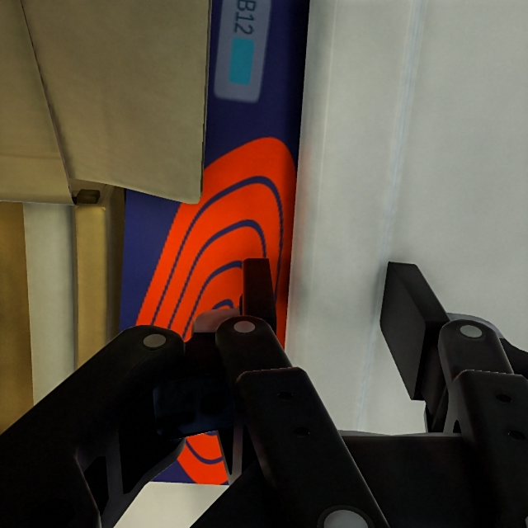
After a 2 cm push forward along its pointing axis, is the end effector still shy of the point at <132, 526>?
A) No
B) Yes
B)
The point at <120, 256> within 10 cm of the fingers' ends?
A) No
B) Yes
B)
If I wanted my jaws lined up with the point at <54, 236>, how far would I slide sideways?
A) right by 7.8 cm
B) left by 7.8 cm
B)
How much more must the gripper move forward for its fingers to be level with the point at <54, 236>?
A) 2.4 cm
B) 1.2 cm
C) 4.8 cm
B)
Should the TCP slide left or right to align with the point at <132, 526>?
A) right
B) left
B)
If I want the jaws centered on the point at <54, 236> vertically in the wrist view, how far up or down do I go?
up by 1.2 cm
